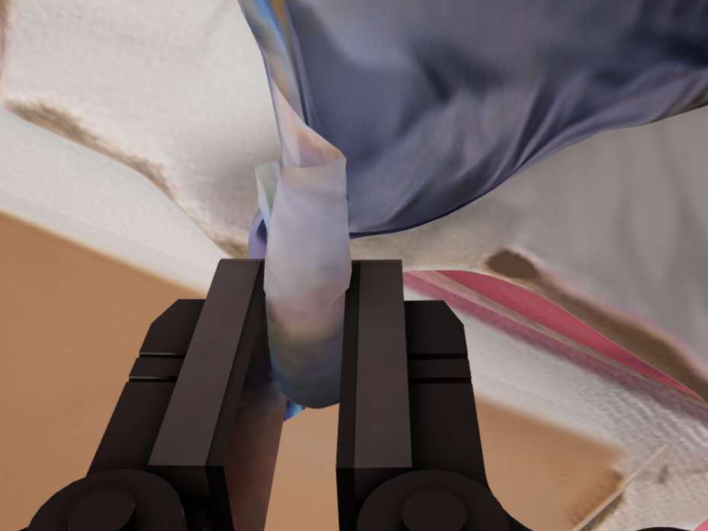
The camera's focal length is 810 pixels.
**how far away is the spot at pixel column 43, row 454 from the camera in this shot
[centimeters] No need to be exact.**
28 cm.

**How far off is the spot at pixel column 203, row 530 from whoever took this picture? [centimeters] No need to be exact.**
7 cm.

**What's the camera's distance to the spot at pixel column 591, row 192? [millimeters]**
189 mm.

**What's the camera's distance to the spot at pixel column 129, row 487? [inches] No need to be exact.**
3 in.

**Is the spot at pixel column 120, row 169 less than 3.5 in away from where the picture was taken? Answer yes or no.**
No.

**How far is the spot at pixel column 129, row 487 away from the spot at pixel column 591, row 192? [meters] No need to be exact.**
0.15 m.

